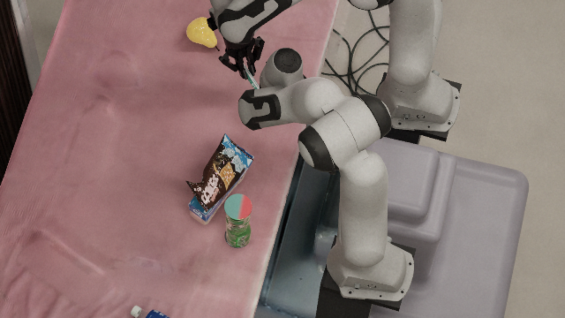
[request] Looking at this photo, is the spot at <328, 152> or the yellow pear seen at <203, 34> farther from where the picture was taken?
[reply] the yellow pear seen at <203, 34>
[request] Looking at this photo, is the spot at <361, 160> or the spot at <229, 143> farther from where the picture was taken?
[reply] the spot at <229, 143>
[request] Looking at this photo, is the spot at <435, 315> or the spot at <400, 10> farther from where the picture was taken?
[reply] the spot at <435, 315>
[request] i need the depth for the spot at <245, 3>
[reply] 4.04 meters
